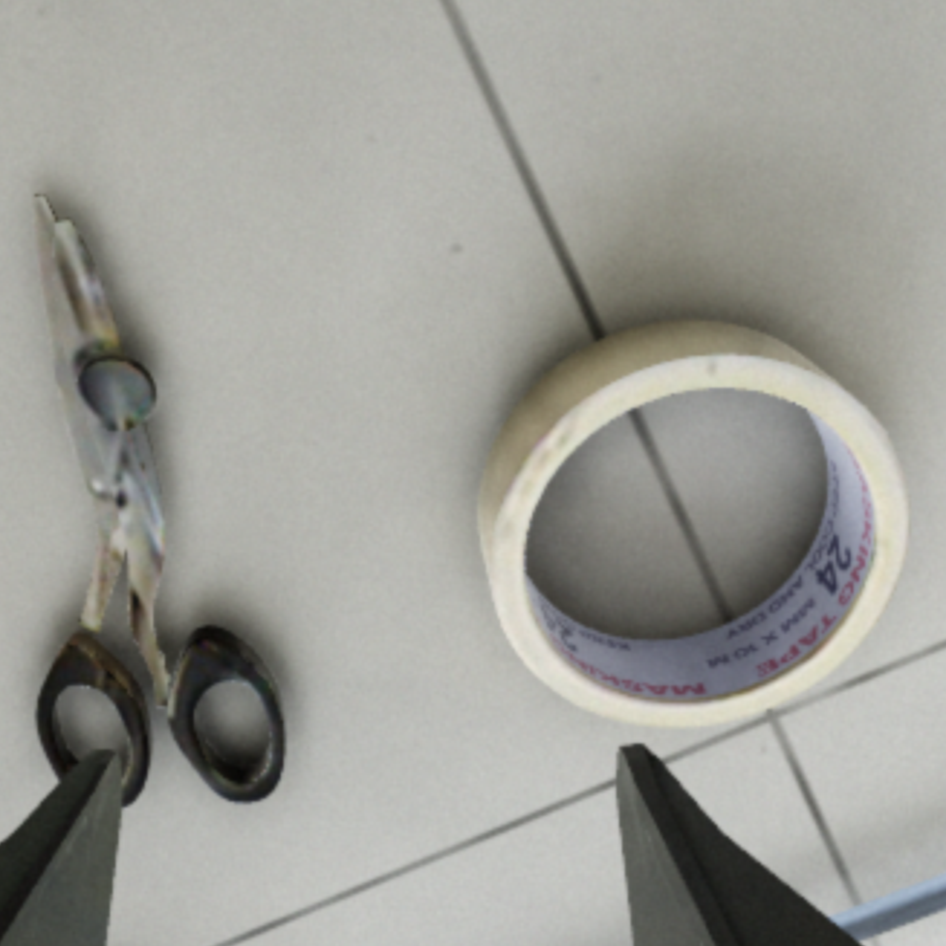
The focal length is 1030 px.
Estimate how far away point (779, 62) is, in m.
0.212
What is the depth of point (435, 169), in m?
0.218
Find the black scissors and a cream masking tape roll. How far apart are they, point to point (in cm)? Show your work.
Black scissors: pixel (70, 299), depth ~ 22.0 cm
Cream masking tape roll: pixel (857, 496), depth ~ 23.0 cm
Offset across the image ~ 17.7 cm
Depth offset = 23.0 - 22.0 = 1.0 cm
Straight-line distance = sqrt(offset across the image**2 + depth offset**2) = sqrt(17.7**2 + 1.0**2) = 17.7 cm
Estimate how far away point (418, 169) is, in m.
0.218
